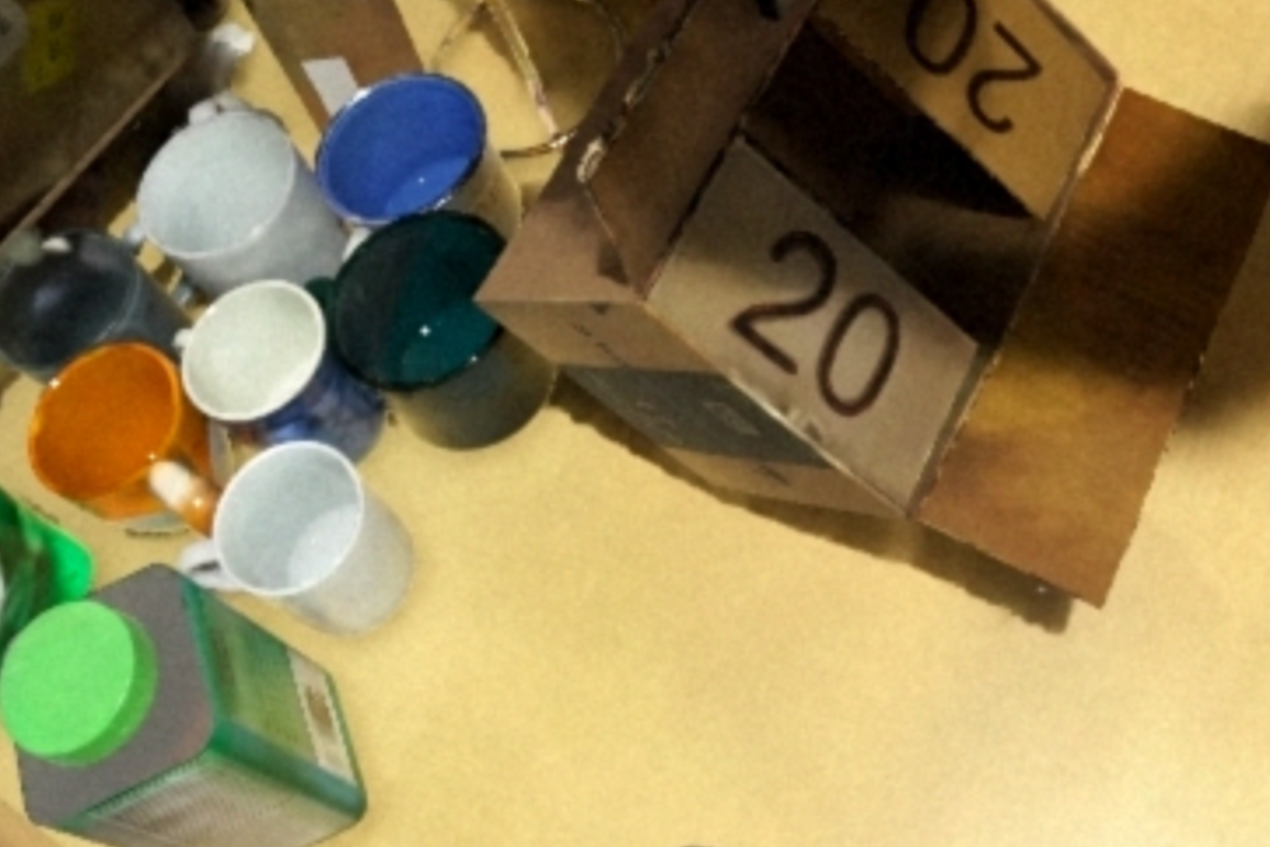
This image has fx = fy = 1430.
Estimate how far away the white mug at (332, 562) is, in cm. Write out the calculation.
Physical size ≈ 10.5 cm
Edges: (227, 489), (397, 608)
Apparent size = √((397 − 227)² + (608 − 489)²) = 208 px
Distance from the camera = focal length × physical size ÷ apparent size = 1430 × 10.5 ÷ 208 = 72.2 cm
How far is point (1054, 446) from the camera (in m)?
0.58
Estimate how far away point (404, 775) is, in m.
0.69
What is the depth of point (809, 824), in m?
0.64
